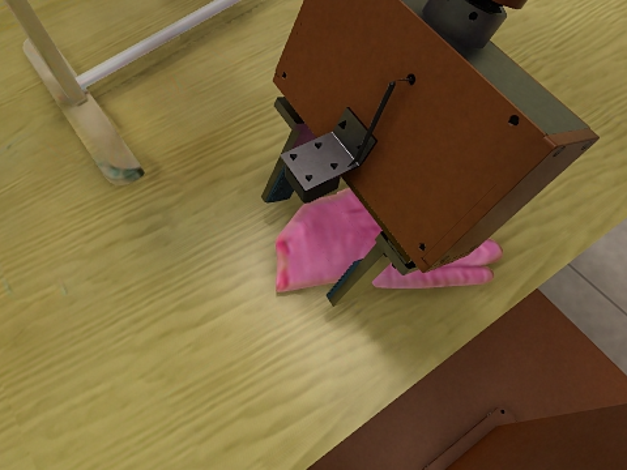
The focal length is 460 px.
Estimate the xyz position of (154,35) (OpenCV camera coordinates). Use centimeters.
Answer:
(-15.1, -19.0, 43.0)

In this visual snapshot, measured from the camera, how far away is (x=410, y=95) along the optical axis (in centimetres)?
22.3

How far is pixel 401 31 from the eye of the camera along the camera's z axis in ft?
0.719

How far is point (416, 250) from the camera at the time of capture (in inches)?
9.40

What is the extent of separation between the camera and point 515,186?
0.195 metres

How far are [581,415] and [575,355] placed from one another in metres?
0.340

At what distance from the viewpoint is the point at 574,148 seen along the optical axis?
0.646 ft

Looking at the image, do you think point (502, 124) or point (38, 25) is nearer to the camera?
point (502, 124)

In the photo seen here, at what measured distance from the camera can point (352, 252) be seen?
13.55 inches

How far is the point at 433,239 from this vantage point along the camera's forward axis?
230 millimetres

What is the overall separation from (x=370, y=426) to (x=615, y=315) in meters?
0.700

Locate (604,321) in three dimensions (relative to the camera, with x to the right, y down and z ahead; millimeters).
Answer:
(649, 195, 1089)

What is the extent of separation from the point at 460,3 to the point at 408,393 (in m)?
0.668

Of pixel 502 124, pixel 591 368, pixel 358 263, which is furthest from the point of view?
pixel 591 368

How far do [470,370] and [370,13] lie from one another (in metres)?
0.678

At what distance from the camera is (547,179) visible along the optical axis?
21.8cm

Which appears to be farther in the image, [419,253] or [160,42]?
[160,42]

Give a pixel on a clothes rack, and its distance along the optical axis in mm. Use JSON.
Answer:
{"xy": [111, 146], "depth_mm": 392}
